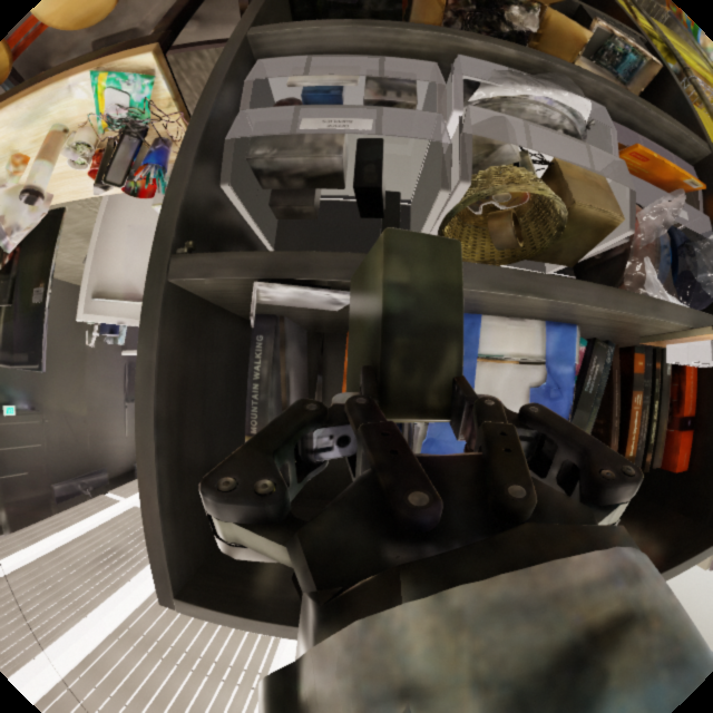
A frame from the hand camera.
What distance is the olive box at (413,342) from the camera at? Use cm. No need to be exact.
15 cm

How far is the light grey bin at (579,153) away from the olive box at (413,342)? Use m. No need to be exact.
0.41 m

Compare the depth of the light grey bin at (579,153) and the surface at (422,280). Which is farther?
The light grey bin at (579,153)

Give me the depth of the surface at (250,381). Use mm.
439 mm

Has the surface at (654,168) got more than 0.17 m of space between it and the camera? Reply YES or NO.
YES

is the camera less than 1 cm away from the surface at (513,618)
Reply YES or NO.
NO

